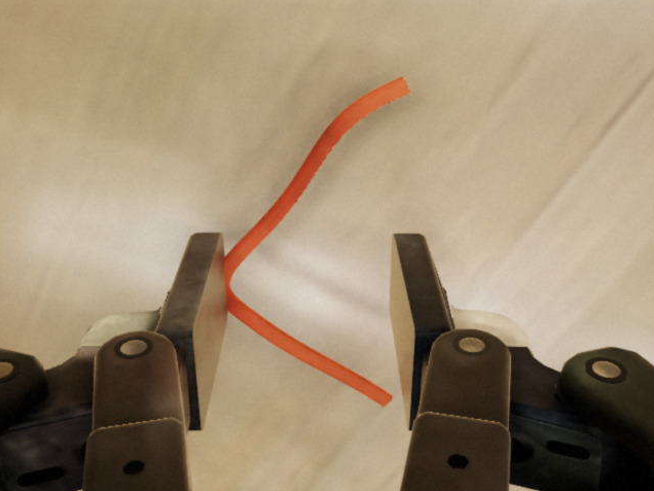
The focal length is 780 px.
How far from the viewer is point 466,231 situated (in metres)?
0.175

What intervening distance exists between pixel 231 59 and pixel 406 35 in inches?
1.36

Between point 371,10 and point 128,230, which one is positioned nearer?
point 371,10

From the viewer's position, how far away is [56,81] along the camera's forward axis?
0.154 metres

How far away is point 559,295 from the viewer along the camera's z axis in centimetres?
18.4

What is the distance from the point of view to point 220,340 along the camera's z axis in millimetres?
155

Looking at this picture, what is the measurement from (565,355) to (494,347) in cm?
8.6

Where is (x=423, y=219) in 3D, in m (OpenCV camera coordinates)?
(0.021, -0.006, 0.173)

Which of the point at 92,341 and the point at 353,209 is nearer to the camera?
the point at 92,341

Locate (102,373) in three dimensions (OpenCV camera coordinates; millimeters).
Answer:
(-32, 18, 111)

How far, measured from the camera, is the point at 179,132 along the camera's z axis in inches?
6.31

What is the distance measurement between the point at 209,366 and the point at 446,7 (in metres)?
0.081

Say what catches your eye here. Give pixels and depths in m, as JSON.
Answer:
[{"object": "small red string", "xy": [288, 201], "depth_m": 0.152}]

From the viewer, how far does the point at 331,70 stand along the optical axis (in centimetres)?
15.5

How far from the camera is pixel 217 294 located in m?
0.150

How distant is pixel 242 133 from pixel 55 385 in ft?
0.219

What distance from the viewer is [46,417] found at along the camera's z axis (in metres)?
0.111

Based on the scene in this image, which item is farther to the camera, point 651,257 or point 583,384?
point 651,257
